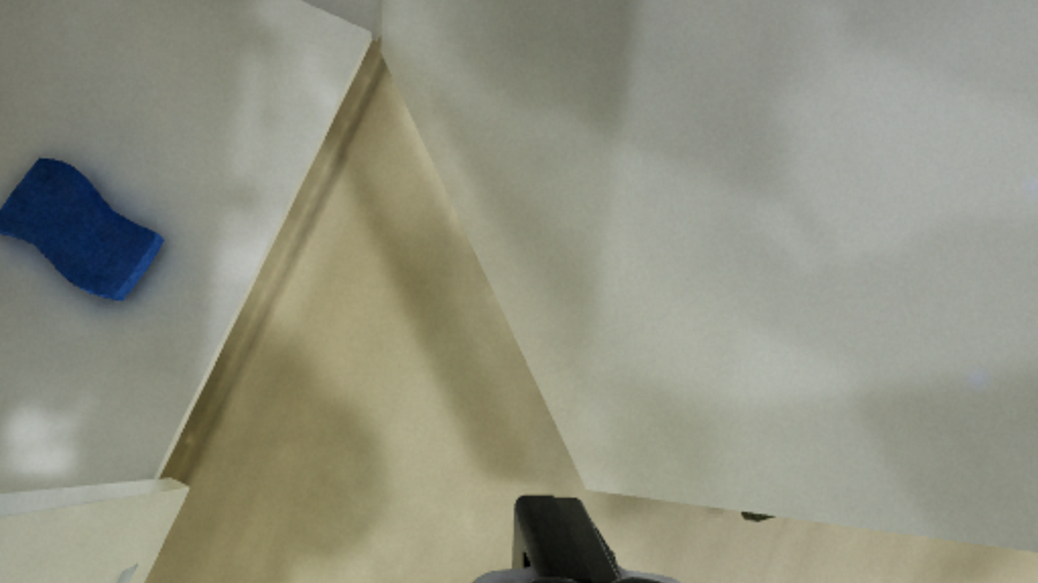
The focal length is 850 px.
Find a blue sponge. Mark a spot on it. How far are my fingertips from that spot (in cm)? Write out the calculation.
Where the fingertips would meet: pixel (544, 541), depth ≈ 16.8 cm
Blue sponge: pixel (94, 230), depth ≈ 66.1 cm
Forward = object depth − fingertip depth = 66.1 − 16.8 = 49.3 cm
Right of the fingertips ≈ -26.9 cm
Down from the fingertips ≈ -13.7 cm
Total distance = √(forward² + right² + down²) = √(49.3² + (-26.9)² + (-13.7)²) = 57.8 cm
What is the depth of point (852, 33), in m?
0.215
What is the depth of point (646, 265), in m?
0.396
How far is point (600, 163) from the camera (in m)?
0.398
